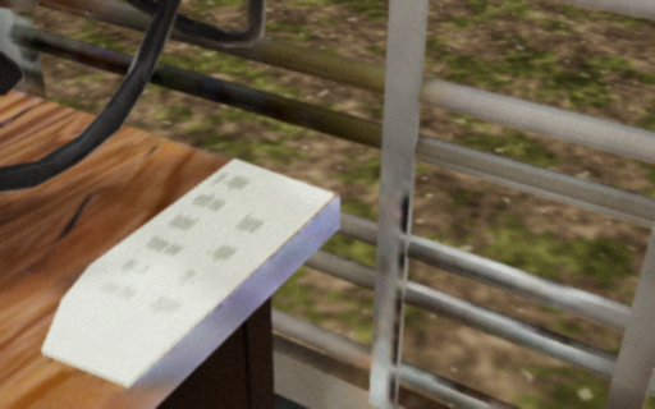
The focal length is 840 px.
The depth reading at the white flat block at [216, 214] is 32.0cm.
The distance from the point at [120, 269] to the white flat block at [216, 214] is 4.6cm.
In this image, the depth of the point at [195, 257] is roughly 29.6cm.
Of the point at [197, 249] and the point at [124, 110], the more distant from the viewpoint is the point at [197, 249].
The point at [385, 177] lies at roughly 40.4cm from the camera.
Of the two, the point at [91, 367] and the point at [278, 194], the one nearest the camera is the point at [91, 367].
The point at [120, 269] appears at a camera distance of 29.0cm.
